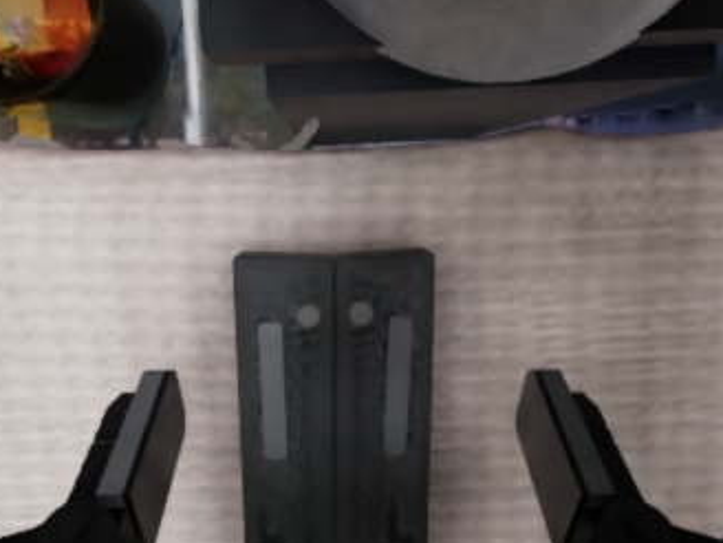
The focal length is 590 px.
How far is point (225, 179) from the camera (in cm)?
18.7
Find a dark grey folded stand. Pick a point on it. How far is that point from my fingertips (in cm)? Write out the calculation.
Where the fingertips would meet: pixel (351, 378), depth ≈ 15.4 cm
Dark grey folded stand: pixel (373, 376), depth ≈ 18.3 cm
Forward = object depth - fingertip depth = 18.3 - 15.4 = 2.9 cm
Right of the fingertips ≈ 0.8 cm
Down from the fingertips ≈ 0.4 cm
Distance = sqrt(forward^2 + right^2 + down^2) = sqrt(2.9^2 + 0.8^2 + 0.4^2) = 3.0 cm
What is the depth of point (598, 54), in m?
0.164
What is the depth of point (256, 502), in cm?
19.1
